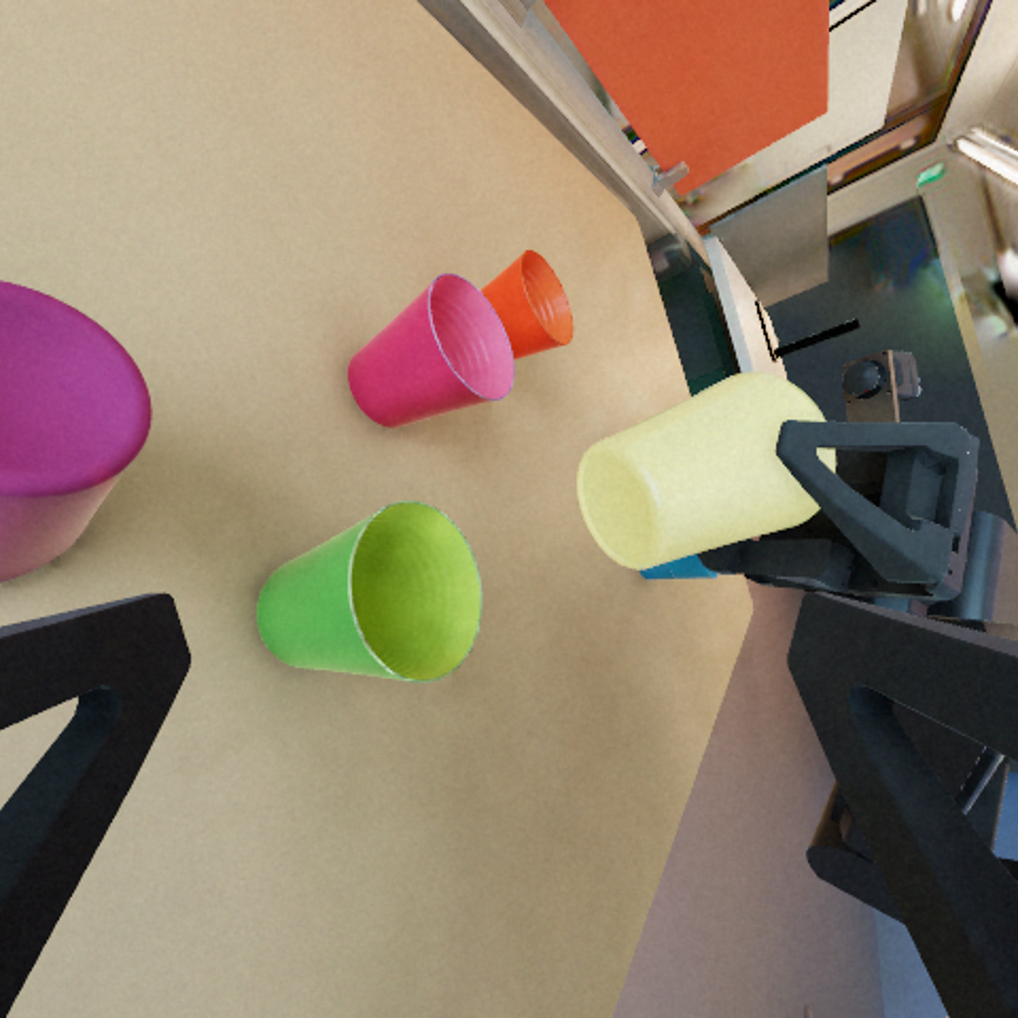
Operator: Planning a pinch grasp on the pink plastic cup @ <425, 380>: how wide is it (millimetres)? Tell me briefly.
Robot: Looks like 66 millimeters.
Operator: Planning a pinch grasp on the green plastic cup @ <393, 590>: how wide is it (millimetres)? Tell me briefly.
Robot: Looks like 68 millimeters.
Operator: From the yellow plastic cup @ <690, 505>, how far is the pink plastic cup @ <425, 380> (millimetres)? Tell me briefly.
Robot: Approximately 165 millimeters.
